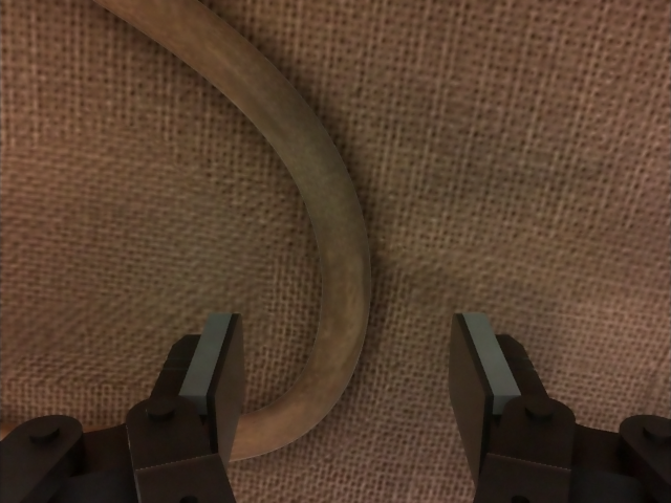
Do you think the point at (526,0) or the point at (120,282) is closer to the camera?
[A] the point at (120,282)
[B] the point at (526,0)
B
How far does the camera sit from the point at (369,231)?
[A] 92.3 cm
[B] 43.1 cm
[C] 197.2 cm
[D] 20.2 cm
D
Can you tell how far the point at (161,151) is from the camera?
[A] 11.7 cm
[B] 19.4 cm
B
Who's farther from the camera here, the point at (230,433) or the point at (260,391)?
[A] the point at (260,391)
[B] the point at (230,433)
A
depth of the point at (448,403)
[A] 5.4 cm
[B] 44.9 cm
[C] 22.2 cm
[D] 10.9 cm
C
